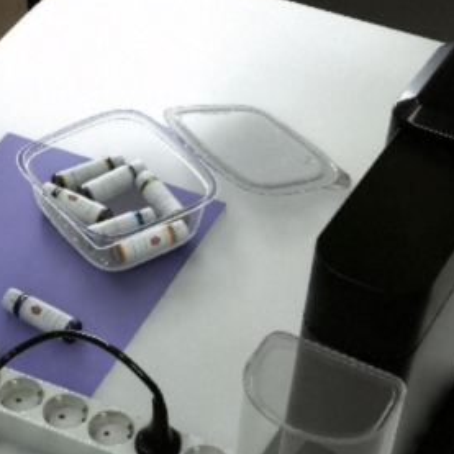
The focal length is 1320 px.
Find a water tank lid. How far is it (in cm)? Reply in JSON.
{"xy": [295, 367], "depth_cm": 87.4}
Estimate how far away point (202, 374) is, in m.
1.19
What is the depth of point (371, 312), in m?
0.85
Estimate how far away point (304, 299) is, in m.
1.26
